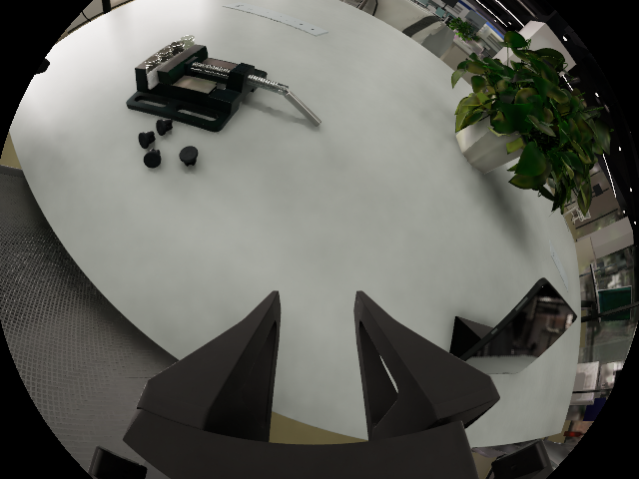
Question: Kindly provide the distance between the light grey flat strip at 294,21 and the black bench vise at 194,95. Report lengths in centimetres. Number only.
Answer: 40.7

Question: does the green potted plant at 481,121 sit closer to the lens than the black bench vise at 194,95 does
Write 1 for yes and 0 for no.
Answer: 0

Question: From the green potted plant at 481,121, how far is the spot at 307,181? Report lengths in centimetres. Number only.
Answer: 36.7

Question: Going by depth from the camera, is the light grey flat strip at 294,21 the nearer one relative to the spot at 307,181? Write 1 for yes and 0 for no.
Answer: 0

